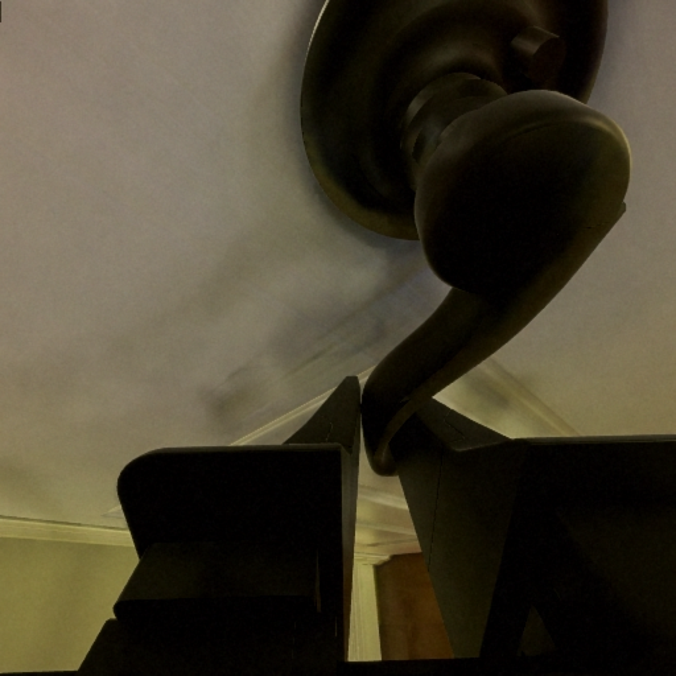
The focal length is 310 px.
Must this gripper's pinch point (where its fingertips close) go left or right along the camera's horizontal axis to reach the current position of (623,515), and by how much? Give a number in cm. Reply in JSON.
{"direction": "right", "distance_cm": 2.6}

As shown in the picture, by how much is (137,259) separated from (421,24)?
105 millimetres

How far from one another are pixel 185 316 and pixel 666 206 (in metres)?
0.173

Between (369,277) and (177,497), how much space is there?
93 mm

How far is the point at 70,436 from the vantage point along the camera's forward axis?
0.766 feet

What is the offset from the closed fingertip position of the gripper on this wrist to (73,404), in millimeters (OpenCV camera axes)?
(-176, 23, 80)

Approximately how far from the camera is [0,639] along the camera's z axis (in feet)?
1.539

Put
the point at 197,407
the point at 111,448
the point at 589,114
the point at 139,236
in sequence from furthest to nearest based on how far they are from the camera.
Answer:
1. the point at 111,448
2. the point at 197,407
3. the point at 139,236
4. the point at 589,114

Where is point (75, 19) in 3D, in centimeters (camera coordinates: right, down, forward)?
(-5.4, -6.6, 6.4)

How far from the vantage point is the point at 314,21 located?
64 millimetres

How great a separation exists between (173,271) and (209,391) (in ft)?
0.292

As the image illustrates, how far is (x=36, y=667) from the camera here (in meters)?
0.478

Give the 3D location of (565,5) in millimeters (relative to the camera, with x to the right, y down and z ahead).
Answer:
(42, -61, 58)

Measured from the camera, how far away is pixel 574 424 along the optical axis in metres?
0.218

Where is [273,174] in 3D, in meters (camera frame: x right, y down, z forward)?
(-0.018, -0.046, 0.088)

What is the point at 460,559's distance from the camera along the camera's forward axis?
0.191ft

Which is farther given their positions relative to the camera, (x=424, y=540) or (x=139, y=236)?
(x=139, y=236)

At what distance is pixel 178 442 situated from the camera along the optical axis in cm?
24.4

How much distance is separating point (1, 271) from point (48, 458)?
0.243 meters

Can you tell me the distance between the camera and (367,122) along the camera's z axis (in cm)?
7.0

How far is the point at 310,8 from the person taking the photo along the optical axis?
0.063m

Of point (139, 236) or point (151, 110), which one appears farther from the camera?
point (139, 236)

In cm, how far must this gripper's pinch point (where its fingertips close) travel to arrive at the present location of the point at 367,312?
3.4

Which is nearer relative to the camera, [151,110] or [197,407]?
[151,110]

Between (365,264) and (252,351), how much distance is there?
73mm

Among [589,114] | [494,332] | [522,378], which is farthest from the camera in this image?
[522,378]

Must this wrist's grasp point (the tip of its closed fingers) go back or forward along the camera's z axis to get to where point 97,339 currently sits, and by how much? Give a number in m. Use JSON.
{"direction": "forward", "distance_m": 0.031}
